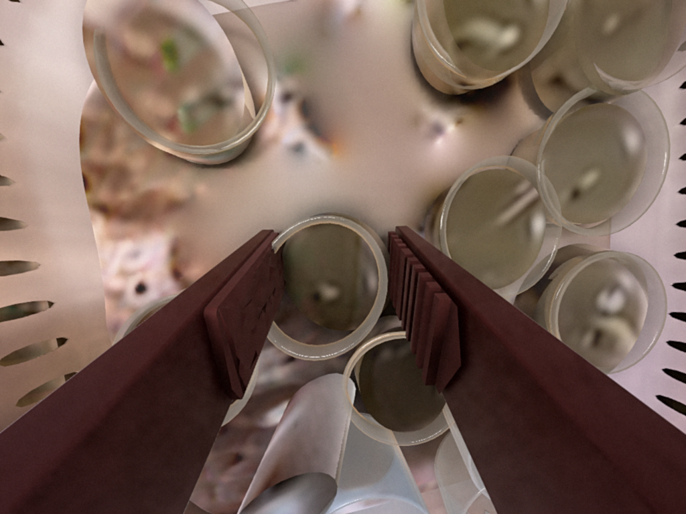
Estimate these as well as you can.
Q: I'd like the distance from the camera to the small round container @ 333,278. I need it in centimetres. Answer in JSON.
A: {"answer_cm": 7.8}
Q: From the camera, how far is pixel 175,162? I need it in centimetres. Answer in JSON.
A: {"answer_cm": 7.7}
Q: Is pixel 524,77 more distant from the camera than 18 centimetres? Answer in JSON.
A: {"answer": false}
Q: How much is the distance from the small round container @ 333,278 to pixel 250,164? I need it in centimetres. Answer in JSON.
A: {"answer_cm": 4.9}
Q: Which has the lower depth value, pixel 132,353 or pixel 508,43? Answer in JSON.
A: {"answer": "pixel 132,353"}
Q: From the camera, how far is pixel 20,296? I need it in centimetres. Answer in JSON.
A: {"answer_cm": 6.8}
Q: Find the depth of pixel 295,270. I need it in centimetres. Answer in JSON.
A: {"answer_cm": 7.9}
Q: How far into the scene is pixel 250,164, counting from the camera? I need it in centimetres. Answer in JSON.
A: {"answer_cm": 8.0}
